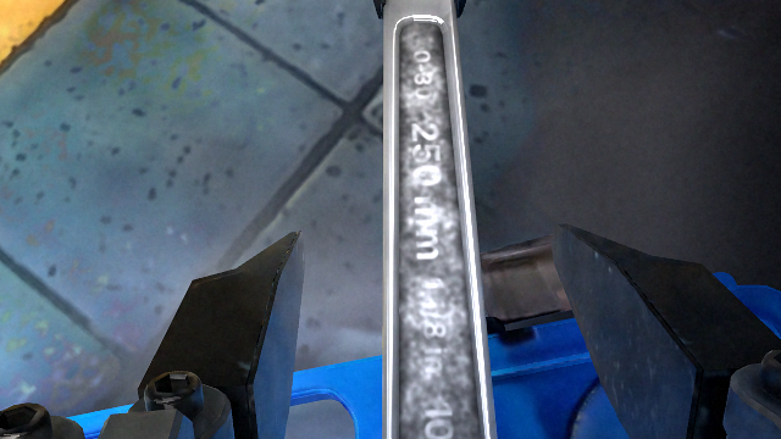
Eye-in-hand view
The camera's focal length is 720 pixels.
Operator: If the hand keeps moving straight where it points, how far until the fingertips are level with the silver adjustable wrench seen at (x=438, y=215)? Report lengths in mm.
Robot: About 41 mm.
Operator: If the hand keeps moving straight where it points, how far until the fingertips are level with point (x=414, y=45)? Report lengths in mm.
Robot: About 71 mm.
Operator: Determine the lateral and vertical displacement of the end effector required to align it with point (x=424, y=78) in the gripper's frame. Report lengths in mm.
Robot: 4 mm right and 19 mm up.
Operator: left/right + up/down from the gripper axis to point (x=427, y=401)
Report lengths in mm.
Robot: 2 mm right and 45 mm down.
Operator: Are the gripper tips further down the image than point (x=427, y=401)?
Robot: No.
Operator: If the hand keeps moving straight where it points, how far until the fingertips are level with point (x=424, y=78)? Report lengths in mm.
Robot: About 65 mm.
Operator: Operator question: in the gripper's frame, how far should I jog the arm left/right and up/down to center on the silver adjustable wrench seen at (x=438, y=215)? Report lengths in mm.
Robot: 6 mm right and 11 mm down.
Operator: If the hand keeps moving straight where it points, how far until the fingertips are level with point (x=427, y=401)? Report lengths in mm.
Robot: About 13 mm.
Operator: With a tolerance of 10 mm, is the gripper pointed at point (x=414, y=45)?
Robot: No
